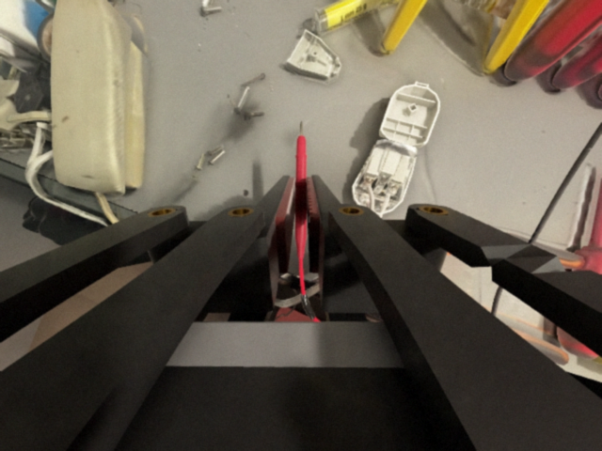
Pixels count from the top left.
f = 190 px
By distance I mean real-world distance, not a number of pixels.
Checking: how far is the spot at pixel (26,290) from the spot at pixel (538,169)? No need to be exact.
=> 30 centimeters
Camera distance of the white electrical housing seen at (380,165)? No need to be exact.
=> 16 centimeters
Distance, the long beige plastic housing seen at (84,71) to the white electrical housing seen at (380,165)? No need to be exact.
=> 22 centimeters
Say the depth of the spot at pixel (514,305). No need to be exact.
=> 17 centimeters
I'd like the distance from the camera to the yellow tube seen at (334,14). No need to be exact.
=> 17 centimeters
